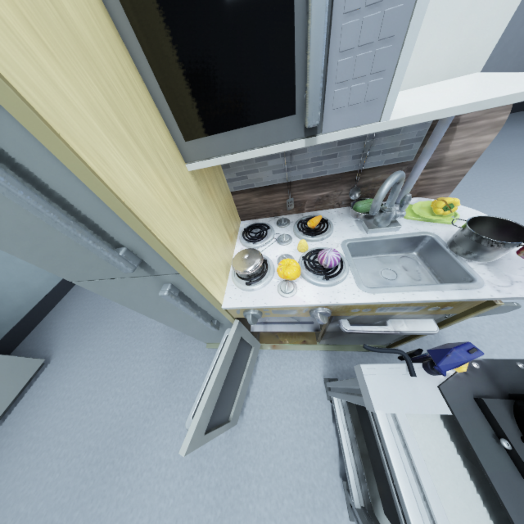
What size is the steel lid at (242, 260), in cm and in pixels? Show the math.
True span ≈ 8.5 cm
Opposite edges: (232, 260), (261, 260)
Span in the image = 261 - 232 = 29 px
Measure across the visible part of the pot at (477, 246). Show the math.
True span ≈ 11.1 cm
Opposite edges: (485, 215), (485, 261)
Span in the image = 261 - 215 = 46 px
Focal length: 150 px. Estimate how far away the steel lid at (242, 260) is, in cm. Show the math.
Depth = focal length × true span / span in the image = 150 × 8.5 / 29 = 44.0 cm
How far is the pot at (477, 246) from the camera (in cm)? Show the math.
Depth = focal length × true span / span in the image = 150 × 11.1 / 46 = 36.2 cm
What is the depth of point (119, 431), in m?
0.714
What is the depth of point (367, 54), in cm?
19.5
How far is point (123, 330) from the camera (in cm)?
105.0
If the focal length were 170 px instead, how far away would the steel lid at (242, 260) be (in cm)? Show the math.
Depth = focal length × true span / span in the image = 170 × 8.5 / 29 = 49.8 cm
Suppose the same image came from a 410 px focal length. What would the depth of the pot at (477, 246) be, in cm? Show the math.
Depth = focal length × true span / span in the image = 410 × 11.1 / 46 = 98.9 cm
